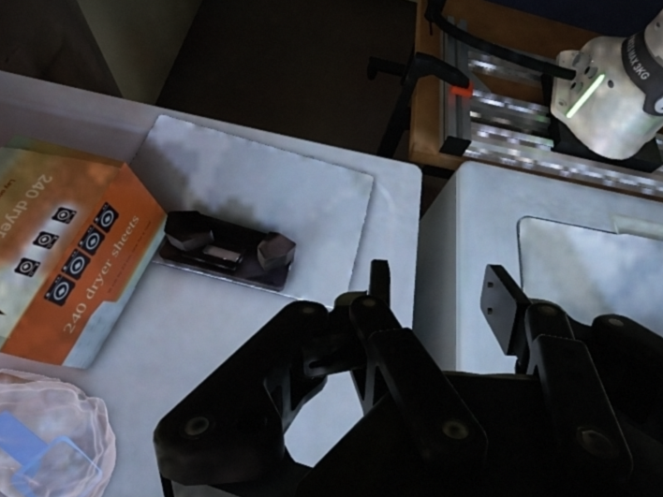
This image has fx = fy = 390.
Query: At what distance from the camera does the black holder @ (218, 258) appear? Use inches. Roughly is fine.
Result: 18 in
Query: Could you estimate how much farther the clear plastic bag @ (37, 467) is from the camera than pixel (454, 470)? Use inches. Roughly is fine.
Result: 9 in
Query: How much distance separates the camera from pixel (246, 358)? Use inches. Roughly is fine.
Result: 4 in
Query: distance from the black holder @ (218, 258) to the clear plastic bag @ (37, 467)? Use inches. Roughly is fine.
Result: 9 in
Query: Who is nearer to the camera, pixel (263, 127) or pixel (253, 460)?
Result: pixel (253, 460)
